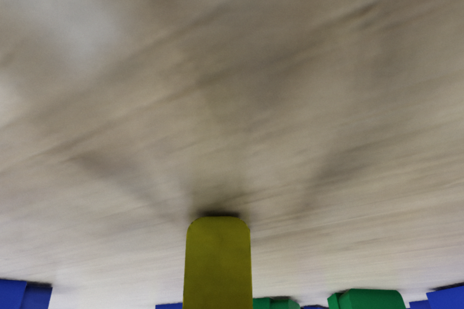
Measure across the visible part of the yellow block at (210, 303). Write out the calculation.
Actual size ≈ 2.8 cm
Endpoints: (182, 303), (252, 305)
Apparent size = sqrt((252 - 182)^2 + (305 - 303)^2) = 70 px
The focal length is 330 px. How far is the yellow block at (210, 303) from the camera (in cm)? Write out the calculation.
Distance from the camera = focal length * actual size / apparent size = 330 * 2.8 / 70 = 13.2 cm
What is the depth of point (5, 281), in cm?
26.7
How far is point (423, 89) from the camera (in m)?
0.081
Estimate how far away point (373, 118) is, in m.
0.091
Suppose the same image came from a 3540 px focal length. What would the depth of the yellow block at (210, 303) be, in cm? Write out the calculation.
Distance from the camera = focal length * actual size / apparent size = 3540 * 2.8 / 70 = 141.6 cm
